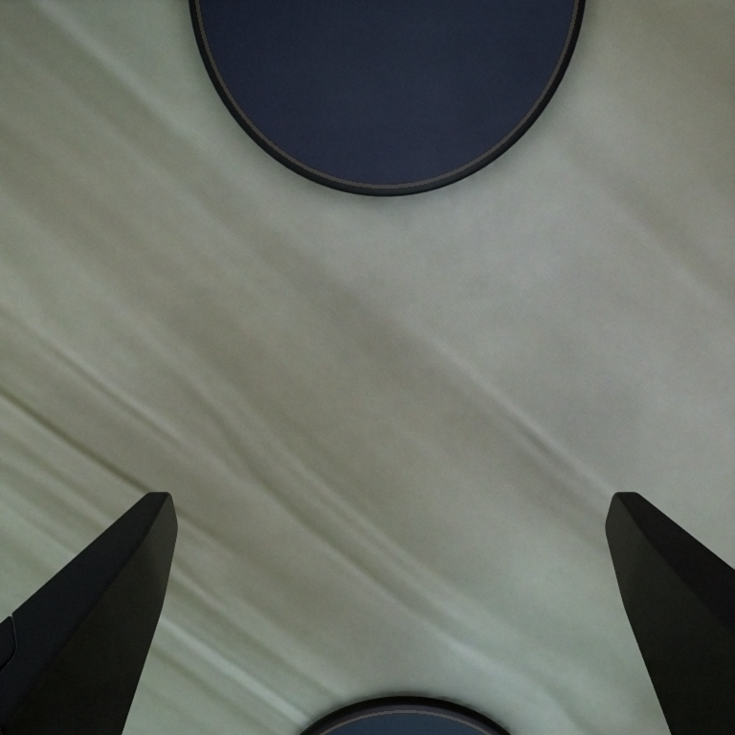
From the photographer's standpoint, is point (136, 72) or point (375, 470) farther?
point (375, 470)

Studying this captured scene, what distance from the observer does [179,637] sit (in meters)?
0.240

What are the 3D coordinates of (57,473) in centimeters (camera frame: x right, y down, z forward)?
(-10.9, 3.7, 22.3)

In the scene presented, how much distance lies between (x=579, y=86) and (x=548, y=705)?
0.727 ft

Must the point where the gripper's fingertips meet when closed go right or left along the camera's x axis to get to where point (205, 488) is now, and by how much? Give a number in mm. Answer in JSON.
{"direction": "left", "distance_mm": 62}

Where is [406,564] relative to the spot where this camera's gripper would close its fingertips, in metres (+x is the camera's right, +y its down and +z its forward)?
(0.009, 0.043, 0.107)

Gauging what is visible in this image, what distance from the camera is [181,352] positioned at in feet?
0.693

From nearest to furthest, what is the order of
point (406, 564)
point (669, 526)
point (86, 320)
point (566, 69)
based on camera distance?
point (669, 526), point (566, 69), point (86, 320), point (406, 564)

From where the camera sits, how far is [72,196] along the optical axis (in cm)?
19.9

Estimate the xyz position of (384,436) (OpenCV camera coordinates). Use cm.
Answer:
(0.6, 2.4, 21.8)

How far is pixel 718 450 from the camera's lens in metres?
0.217

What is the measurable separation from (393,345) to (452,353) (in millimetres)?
20

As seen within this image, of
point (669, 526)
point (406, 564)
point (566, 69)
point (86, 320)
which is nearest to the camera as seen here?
point (669, 526)

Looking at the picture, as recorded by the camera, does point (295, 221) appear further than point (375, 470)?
No

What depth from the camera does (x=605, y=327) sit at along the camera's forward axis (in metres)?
0.207

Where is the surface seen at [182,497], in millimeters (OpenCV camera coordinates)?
(-66, 46, 225)

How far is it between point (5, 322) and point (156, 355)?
0.165ft

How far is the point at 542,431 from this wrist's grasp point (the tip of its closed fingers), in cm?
10.8

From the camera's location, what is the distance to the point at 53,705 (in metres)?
0.083

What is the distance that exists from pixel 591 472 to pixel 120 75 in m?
0.198

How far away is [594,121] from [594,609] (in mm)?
170

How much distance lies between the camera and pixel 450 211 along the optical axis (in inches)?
7.80

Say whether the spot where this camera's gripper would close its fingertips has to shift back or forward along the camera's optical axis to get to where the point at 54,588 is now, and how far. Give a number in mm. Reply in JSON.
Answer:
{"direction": "back", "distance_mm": 29}

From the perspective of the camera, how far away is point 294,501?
225mm

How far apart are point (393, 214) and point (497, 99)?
44 millimetres

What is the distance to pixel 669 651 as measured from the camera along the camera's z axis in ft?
0.334

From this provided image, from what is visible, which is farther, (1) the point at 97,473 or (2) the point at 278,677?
(2) the point at 278,677
